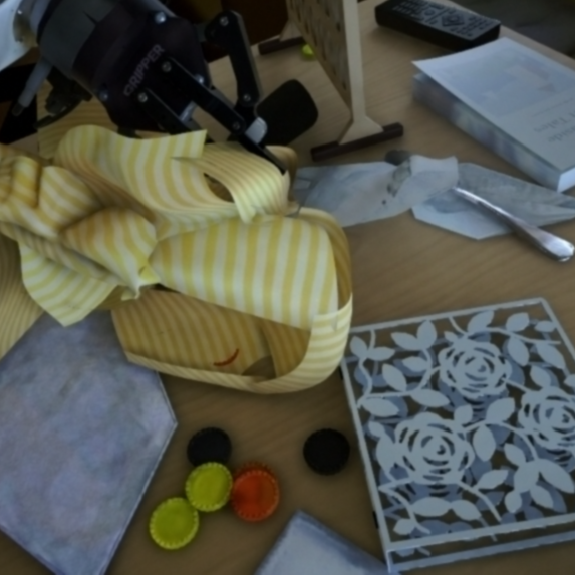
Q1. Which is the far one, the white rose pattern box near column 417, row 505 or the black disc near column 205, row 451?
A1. The black disc

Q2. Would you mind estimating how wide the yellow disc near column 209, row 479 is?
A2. 3.2 centimeters

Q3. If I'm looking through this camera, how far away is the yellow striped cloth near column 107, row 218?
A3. 38.5 centimeters

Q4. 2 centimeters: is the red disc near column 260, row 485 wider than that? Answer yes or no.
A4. Yes

